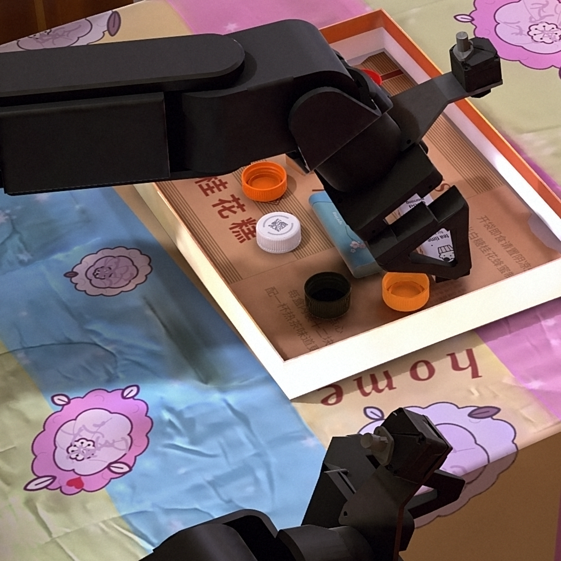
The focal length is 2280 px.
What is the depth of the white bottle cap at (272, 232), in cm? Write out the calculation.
True span ≈ 3.0 cm
Edge pixels: (256, 232), (300, 232)
Span in the image = 300 − 256 = 44 px
Depth = focal length × true span ÷ span in the image = 2280 × 3.0 ÷ 44 = 155.5 cm
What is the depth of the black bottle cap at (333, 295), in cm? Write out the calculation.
True span ≈ 3.0 cm
Edge pixels: (304, 295), (351, 295)
Span in the image = 351 − 304 = 47 px
Depth = focal length × true span ÷ span in the image = 2280 × 3.0 ÷ 47 = 145.5 cm
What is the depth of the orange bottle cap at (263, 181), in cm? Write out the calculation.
True span ≈ 3.1 cm
Edge pixels: (242, 181), (286, 181)
Span in the image = 286 − 242 = 44 px
Depth = focal length × true span ÷ span in the image = 2280 × 3.1 ÷ 44 = 160.6 cm
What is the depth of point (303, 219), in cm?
155.1
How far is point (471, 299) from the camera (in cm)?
144.3
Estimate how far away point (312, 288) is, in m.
1.489
